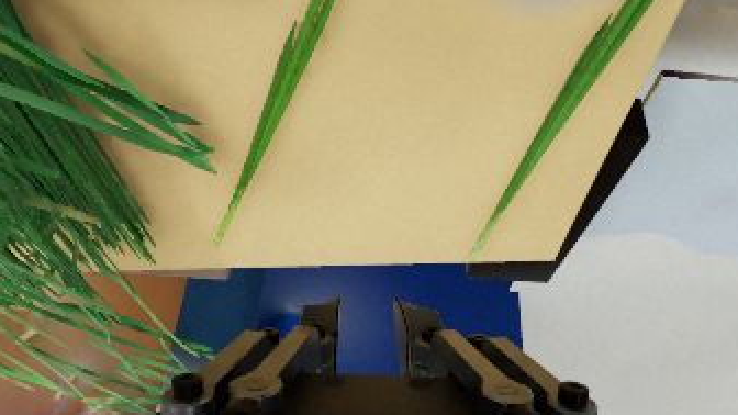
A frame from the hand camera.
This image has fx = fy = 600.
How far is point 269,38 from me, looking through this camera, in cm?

around 23.2 cm

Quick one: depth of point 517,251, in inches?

around 14.3 in

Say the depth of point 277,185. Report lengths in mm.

around 318 mm

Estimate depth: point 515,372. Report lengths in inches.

around 5.4 in

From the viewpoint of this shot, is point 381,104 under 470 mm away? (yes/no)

yes

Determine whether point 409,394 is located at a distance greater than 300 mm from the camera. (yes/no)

no

